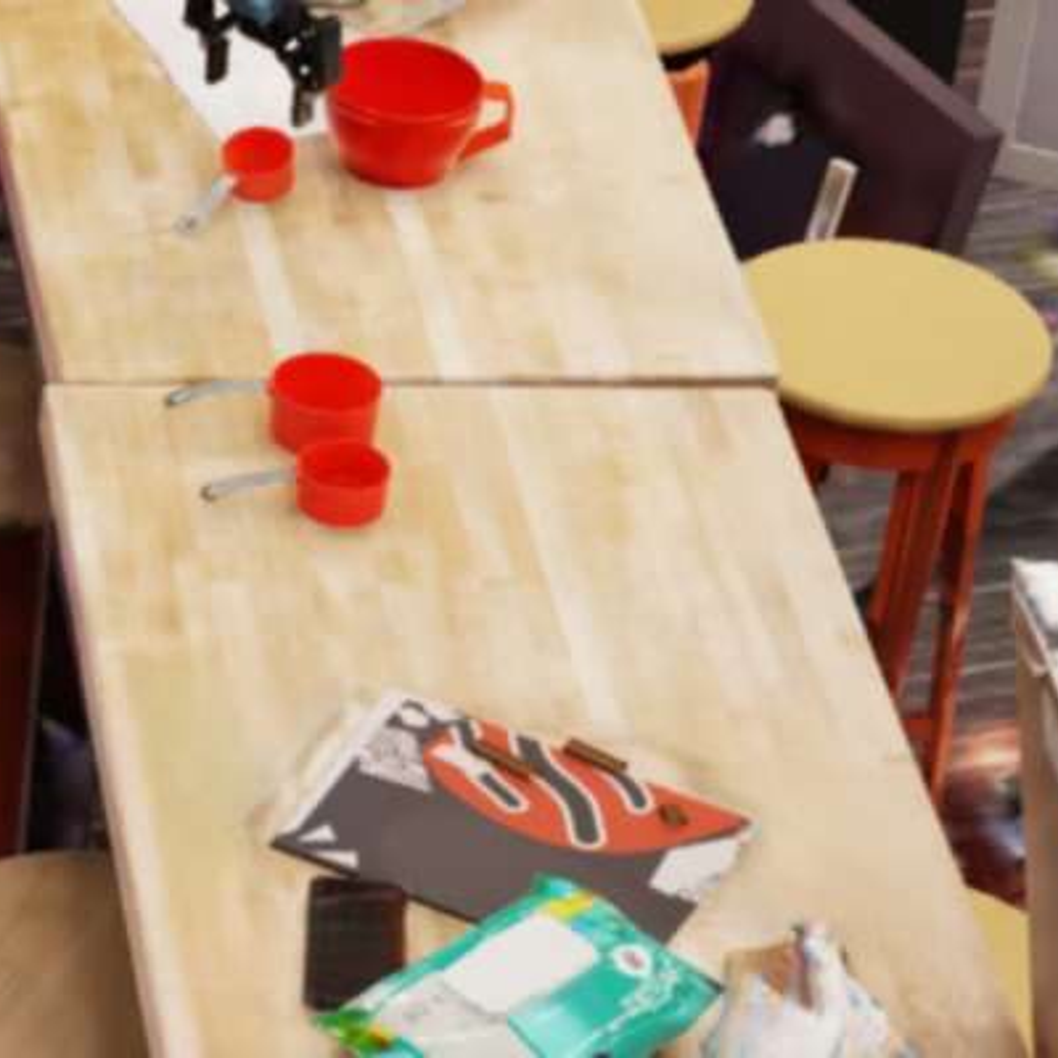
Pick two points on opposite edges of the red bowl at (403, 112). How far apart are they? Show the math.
Actual size ≈ 16.9 cm
Opposite edges: (322, 113), (512, 113)
Size in the image = 512 - 322 = 190 px
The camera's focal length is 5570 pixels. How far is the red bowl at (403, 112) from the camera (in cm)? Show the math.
Depth = focal length × actual size / size in the image = 5570 × 16.9 / 190 = 495.4 cm
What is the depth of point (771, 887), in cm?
396.4
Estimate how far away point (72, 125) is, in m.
4.752
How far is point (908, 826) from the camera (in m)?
4.038
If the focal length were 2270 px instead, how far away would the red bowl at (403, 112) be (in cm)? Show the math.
Depth = focal length × actual size / size in the image = 2270 × 16.9 / 190 = 201.9 cm
